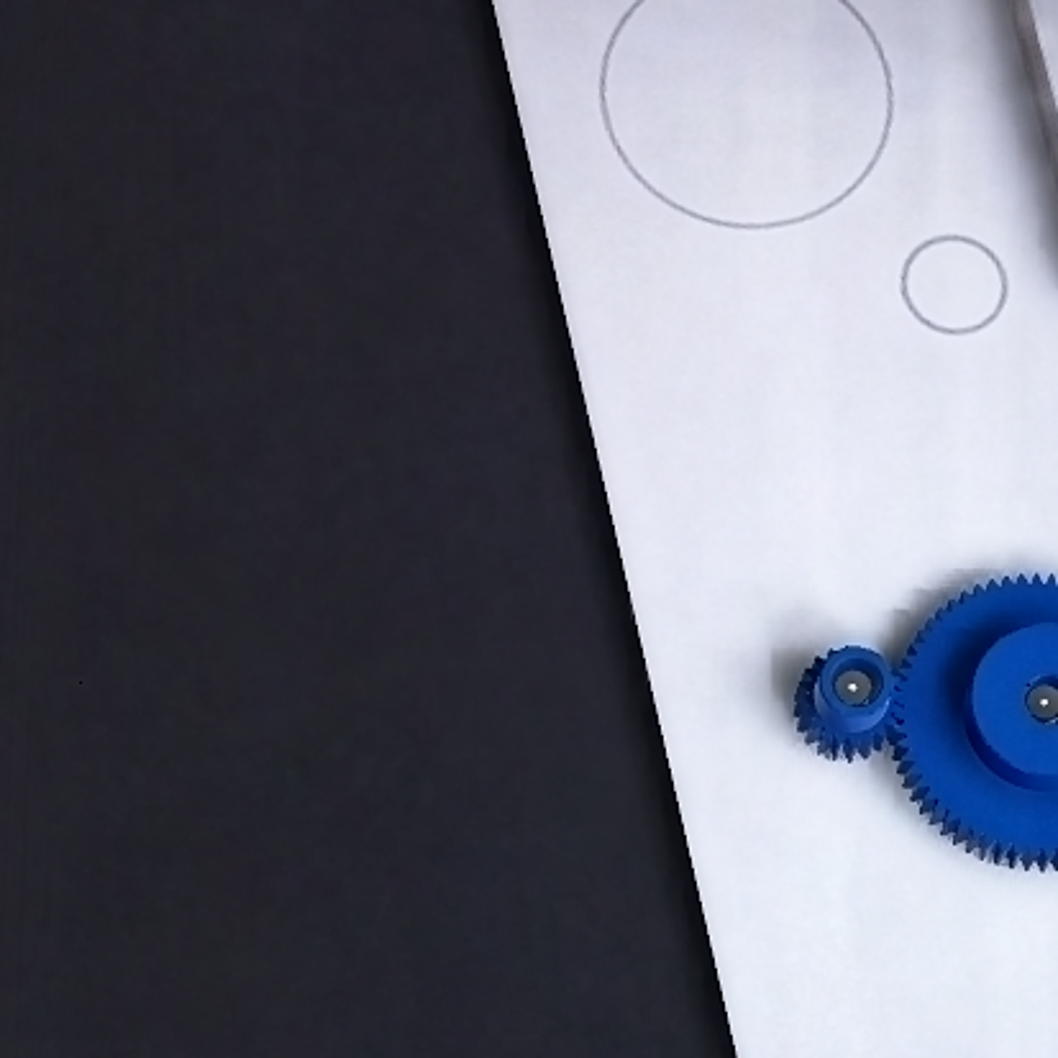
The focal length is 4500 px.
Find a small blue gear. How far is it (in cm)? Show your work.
Location: (854, 731)
Edges: (799, 681), (896, 725)
Span in pixels = √((896 - 799)² + (725 - 681)²) = 107 px
Physical span ≈ 2.2 cm
Distance from the camera = focal length × physical span / span in pixels = 4500 × 2.2 / 107 = 92.5 cm
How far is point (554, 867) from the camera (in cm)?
92.6
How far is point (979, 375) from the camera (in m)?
0.961
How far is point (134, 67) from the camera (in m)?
0.963
